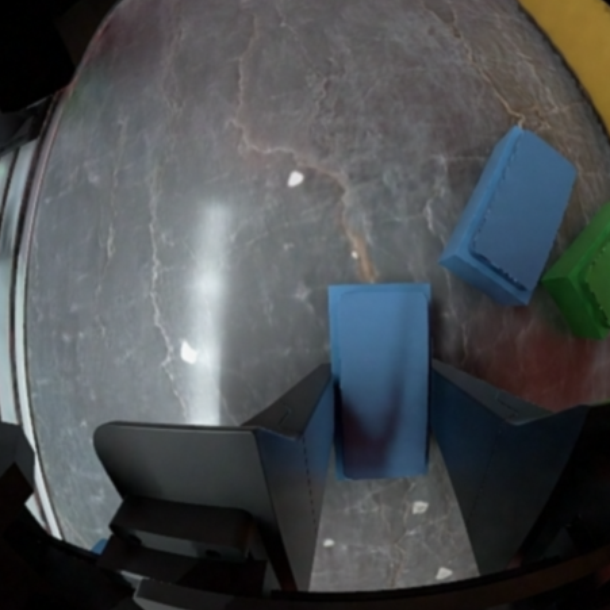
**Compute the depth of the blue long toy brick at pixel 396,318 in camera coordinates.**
9.0 centimeters.

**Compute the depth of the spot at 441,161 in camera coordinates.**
11.4 centimeters.

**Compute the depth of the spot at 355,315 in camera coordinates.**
9.1 centimeters.

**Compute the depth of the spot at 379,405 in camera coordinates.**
9.0 centimeters.

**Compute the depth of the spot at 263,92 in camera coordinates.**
12.3 centimeters.

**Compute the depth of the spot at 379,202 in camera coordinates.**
11.6 centimeters.

